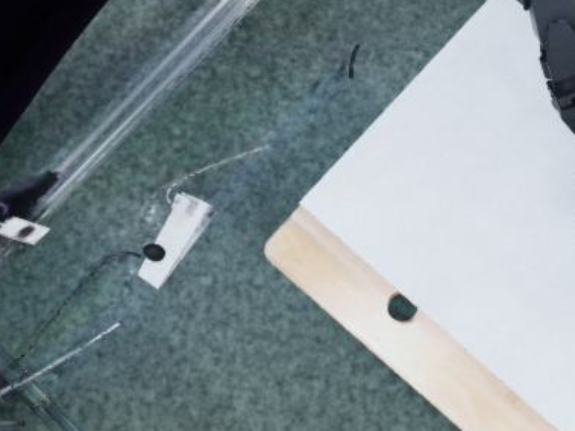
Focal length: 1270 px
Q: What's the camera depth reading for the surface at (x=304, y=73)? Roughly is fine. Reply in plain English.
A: I'd estimate 283 cm.
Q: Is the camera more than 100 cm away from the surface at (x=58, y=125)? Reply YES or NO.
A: YES
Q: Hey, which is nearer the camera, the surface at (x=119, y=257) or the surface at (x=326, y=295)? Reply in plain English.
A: Pretty sure it's the surface at (x=326, y=295).
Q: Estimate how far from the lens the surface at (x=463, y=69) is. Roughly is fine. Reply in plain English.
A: It's 212 cm away.
